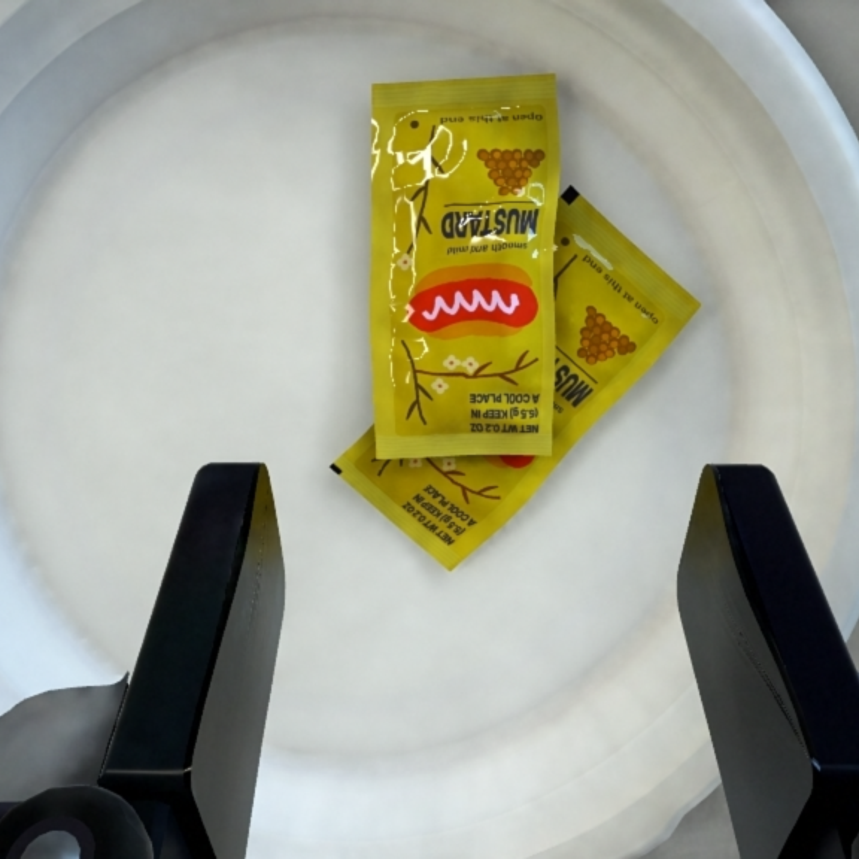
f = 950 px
Would you mind estimating how wide the yellow sachets at <430, 176> is?
38 mm
Give me the longest visible dimension of the yellow sachets at <430, 176>.
77 mm
From where this photo was taken, how far away is the yellow sachets at <430, 176>?
193 mm
